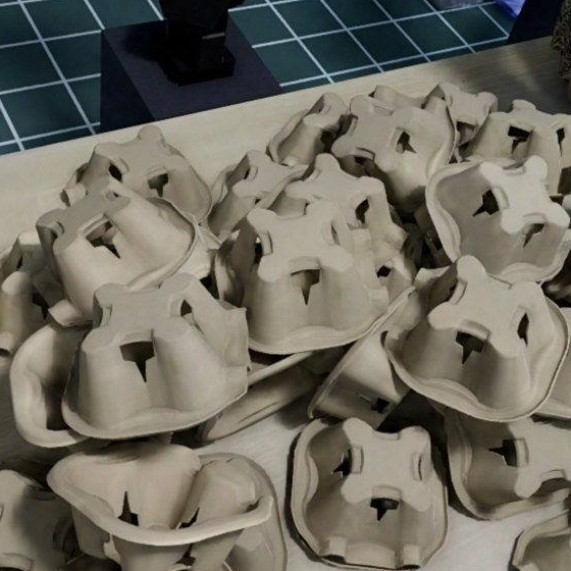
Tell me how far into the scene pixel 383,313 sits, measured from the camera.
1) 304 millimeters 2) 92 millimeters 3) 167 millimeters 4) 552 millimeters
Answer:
4) 552 millimeters
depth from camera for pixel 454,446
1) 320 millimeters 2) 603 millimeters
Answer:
2) 603 millimeters
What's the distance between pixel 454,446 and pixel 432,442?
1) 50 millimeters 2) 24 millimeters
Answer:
2) 24 millimeters
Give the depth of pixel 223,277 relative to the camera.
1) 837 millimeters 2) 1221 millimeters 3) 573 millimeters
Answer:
3) 573 millimeters
